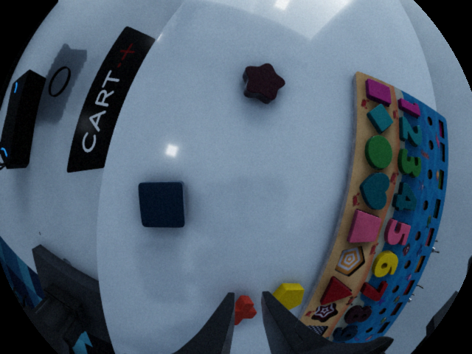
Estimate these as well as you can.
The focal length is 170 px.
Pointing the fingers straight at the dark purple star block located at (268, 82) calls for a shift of 2 centimeters to the right and 14 centimeters up.
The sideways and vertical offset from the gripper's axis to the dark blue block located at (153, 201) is 6 centimeters to the left and 6 centimeters up.
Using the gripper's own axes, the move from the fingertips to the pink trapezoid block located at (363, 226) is 11 centimeters to the right, 3 centimeters up and 4 centimeters forward.
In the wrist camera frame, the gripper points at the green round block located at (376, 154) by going up.
